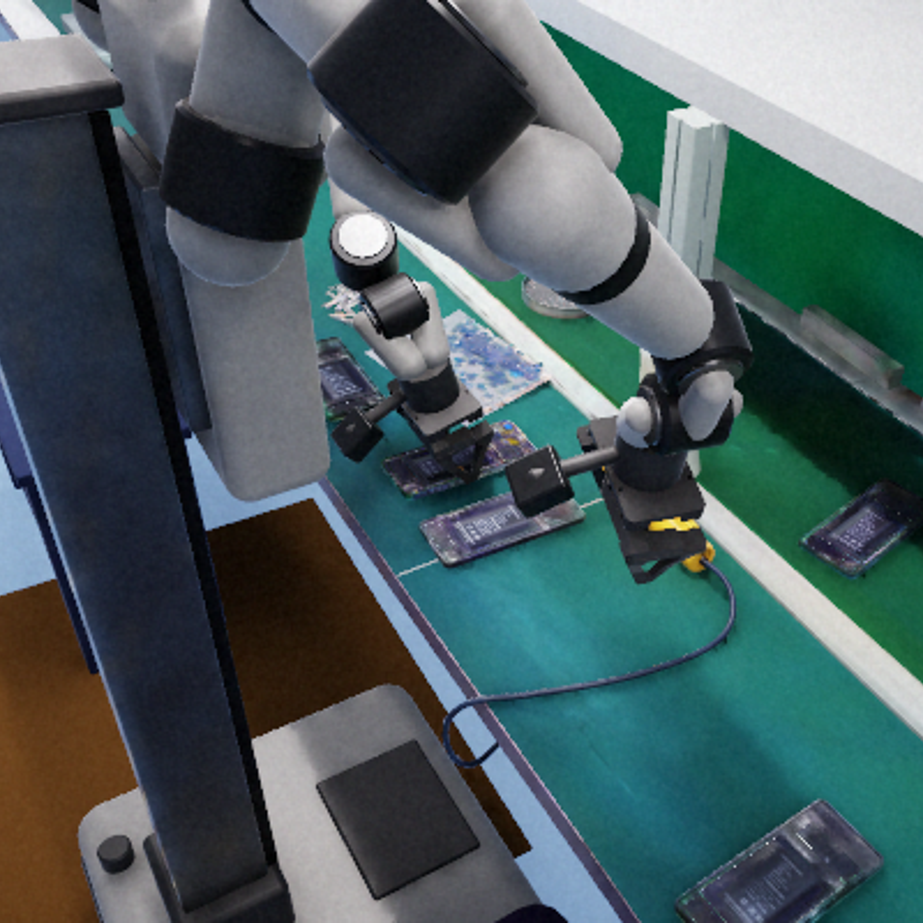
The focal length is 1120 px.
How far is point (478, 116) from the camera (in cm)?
47.9
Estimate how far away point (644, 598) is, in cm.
109.3
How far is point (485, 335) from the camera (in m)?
1.432
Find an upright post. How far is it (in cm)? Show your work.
Location: (698, 194)
Opposite edges: (662, 189), (722, 195)
Size in the image = √((722 − 662)² + (195 − 189)²) = 60 px
Physical size ≈ 5.6 cm
Depth = focal length × physical size / size in the image = 1120 × 5.6 / 60 = 104.5 cm
